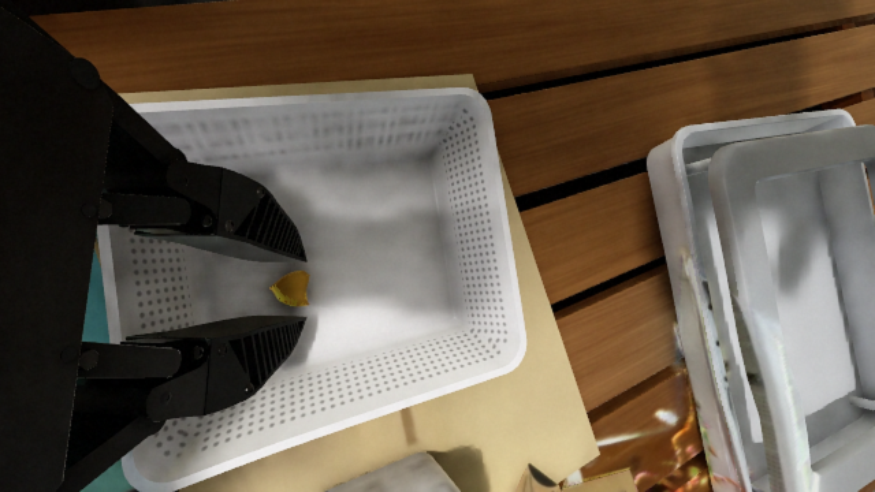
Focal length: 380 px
### From where the fingers are now, what move reaches the orange-yellow curved fragment at pixel x=287, y=289? Give all three directions.
The orange-yellow curved fragment at pixel x=287, y=289 is 0.1 cm to the right, 0.0 cm down and 0.5 cm forward.

### How far left/right, up/down and in/out from the fingertips is the shallow plastic tray at pixel x=812, y=153?
Roughly 31.8 cm to the right, 9.2 cm up and 10.7 cm forward.

### Checking alignment with the point at x=643, y=241: does the arm go left or right?
The answer is right.

### For the next grasp on the point at x=723, y=407, shift left or shift right?
Right, judging by the image.

### For pointing straight at the point at x=807, y=200, is the needed shift up or down in the camera frame?
In the picture, up.

### How far in the gripper's pointing direction does the point at x=807, y=200 lie beyond the fingertips?
About 19.6 cm, forward only.

